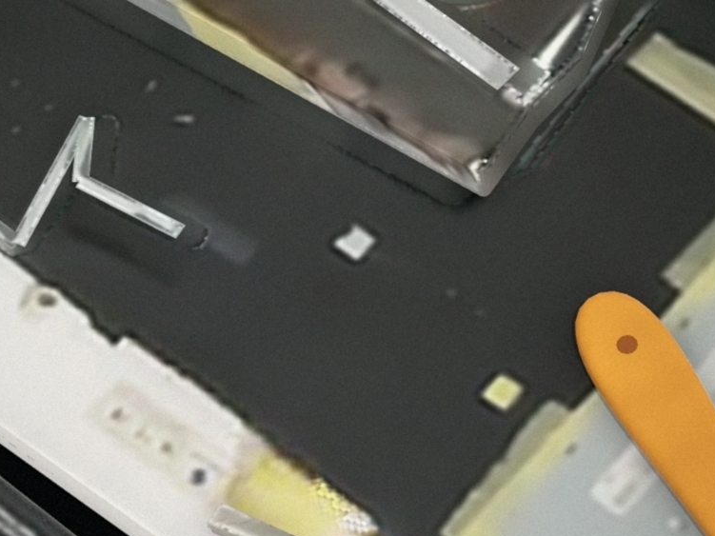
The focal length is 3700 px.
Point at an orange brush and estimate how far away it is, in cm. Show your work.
Location: (647, 355)
Edges: (634, 440), (706, 392)
Size in pixels = √((706 − 634)² + (440 − 392)²) = 87 px
True size ≈ 1.8 cm
Distance = focal length × true size ÷ size in pixels = 3700 × 1.8 ÷ 87 = 76.6 cm
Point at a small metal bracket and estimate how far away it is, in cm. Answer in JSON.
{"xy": [252, 527], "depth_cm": 76.8}
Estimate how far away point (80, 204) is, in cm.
82.1
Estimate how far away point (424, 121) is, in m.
0.81
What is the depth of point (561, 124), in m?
0.81
